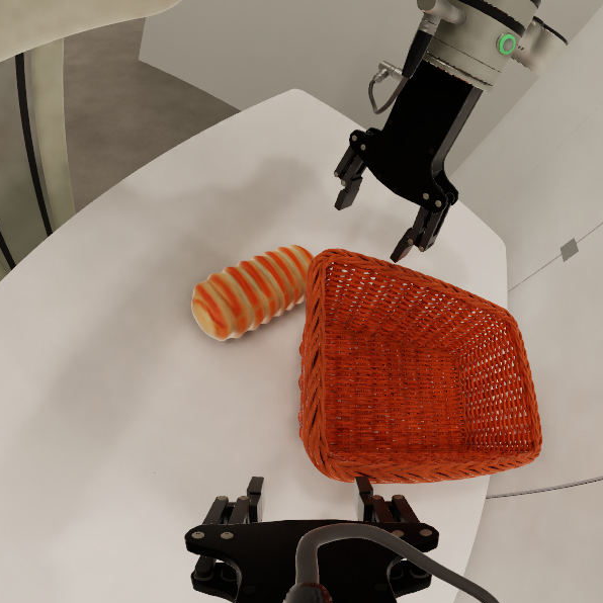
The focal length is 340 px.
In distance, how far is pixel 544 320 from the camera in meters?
0.434

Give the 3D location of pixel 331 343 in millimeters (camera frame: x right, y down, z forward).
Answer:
(31, 44, 349)

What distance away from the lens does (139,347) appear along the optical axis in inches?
10.81

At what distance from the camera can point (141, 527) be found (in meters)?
0.202

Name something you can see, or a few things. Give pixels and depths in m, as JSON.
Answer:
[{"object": "orange basket", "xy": [322, 443], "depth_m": 0.202}, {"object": "long bread", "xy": [272, 279], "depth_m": 0.314}]

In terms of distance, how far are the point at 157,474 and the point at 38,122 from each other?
389 millimetres

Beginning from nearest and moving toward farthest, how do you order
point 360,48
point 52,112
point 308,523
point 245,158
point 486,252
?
1. point 308,523
2. point 52,112
3. point 245,158
4. point 486,252
5. point 360,48

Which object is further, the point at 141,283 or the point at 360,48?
the point at 360,48

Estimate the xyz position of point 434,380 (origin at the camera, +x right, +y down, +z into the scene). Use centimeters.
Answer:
(16.1, 9.6, 37.8)

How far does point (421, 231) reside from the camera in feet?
0.777

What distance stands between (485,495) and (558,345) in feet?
0.758

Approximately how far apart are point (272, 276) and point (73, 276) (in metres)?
0.199

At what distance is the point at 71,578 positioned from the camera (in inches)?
6.05

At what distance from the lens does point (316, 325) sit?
0.793ft

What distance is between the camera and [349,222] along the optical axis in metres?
0.470

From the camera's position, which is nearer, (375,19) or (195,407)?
(195,407)

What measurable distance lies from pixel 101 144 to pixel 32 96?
136.5 cm

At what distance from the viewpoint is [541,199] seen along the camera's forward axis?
0.614 meters
